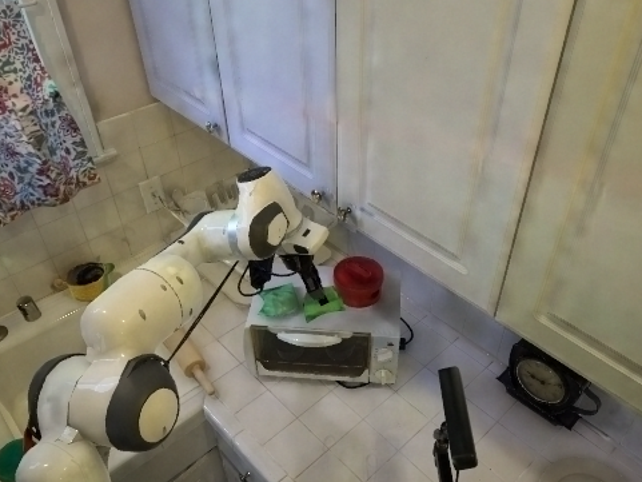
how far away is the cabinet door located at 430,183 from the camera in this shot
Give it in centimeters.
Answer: ~89 centimeters
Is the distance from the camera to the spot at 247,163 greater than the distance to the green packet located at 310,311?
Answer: yep
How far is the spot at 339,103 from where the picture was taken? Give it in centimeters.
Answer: ~97 centimeters
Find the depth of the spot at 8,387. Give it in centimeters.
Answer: ~158 centimeters
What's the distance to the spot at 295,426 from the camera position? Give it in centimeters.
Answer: ~132 centimeters
